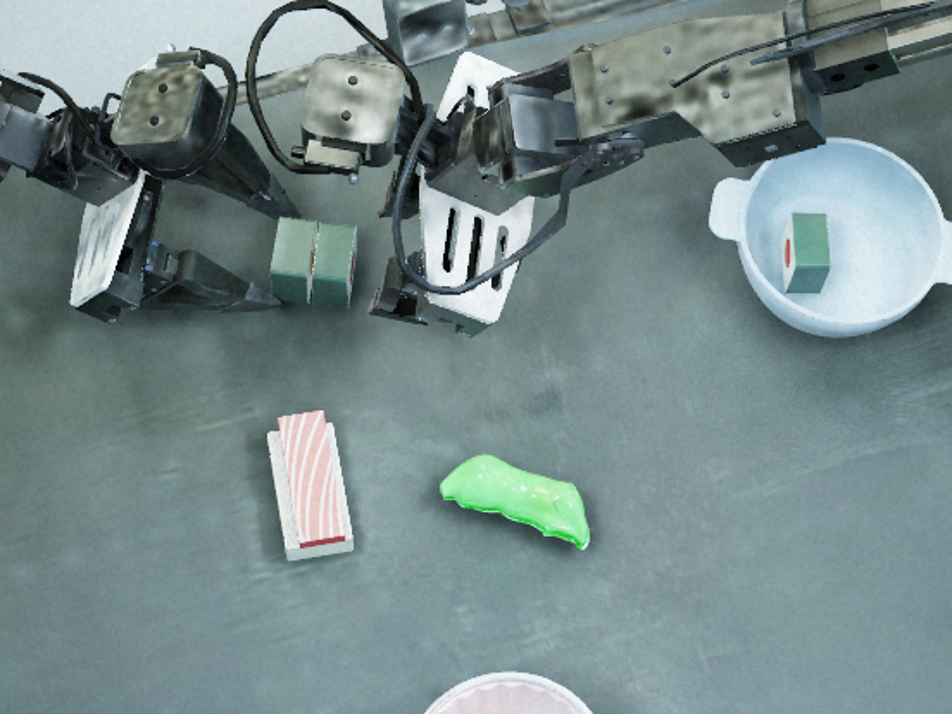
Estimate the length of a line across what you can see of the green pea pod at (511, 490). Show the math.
Real size ≈ 7.8 cm
Edge pixels: (452, 470), (584, 516)
Apparent size = √((584 - 452)² + (516 - 470)²) = 140 px
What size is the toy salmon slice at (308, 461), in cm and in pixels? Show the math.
Real size ≈ 7.7 cm
Edge pixels: (300, 414), (323, 544)
Apparent size = √((323 - 300)² + (544 - 414)²) = 132 px
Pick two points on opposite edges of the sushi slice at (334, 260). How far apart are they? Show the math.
Real size ≈ 4.8 cm
Edge pixels: (328, 305), (339, 224)
Apparent size = √((339 - 328)² + (305 - 224)²) = 82 px
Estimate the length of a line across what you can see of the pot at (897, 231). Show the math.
Real size ≈ 12.4 cm
Edge pixels: (750, 283), (927, 185)
Apparent size = √((927 - 750)² + (283 - 185)²) = 202 px
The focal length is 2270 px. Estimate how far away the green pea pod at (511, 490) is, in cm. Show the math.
Depth = focal length × real size / apparent size = 2270 × 7.8 / 140 = 126.5 cm
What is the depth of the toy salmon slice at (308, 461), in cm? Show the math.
Depth = focal length × real size / apparent size = 2270 × 7.7 / 132 = 132.4 cm
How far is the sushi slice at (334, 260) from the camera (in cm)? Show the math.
Depth = focal length × real size / apparent size = 2270 × 4.8 / 82 = 132.9 cm
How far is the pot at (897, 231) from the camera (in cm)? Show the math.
Depth = focal length × real size / apparent size = 2270 × 12.4 / 202 = 139.3 cm
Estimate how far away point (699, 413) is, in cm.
131.8
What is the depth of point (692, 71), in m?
1.065
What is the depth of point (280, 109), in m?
1.381
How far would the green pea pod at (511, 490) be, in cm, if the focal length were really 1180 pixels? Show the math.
Depth = focal length × real size / apparent size = 1180 × 7.8 / 140 = 65.7 cm
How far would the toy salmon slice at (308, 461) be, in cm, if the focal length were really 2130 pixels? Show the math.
Depth = focal length × real size / apparent size = 2130 × 7.7 / 132 = 124.2 cm
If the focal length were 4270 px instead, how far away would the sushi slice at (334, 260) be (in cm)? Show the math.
Depth = focal length × real size / apparent size = 4270 × 4.8 / 82 = 250.0 cm
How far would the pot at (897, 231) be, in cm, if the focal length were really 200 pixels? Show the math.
Depth = focal length × real size / apparent size = 200 × 12.4 / 202 = 12.3 cm
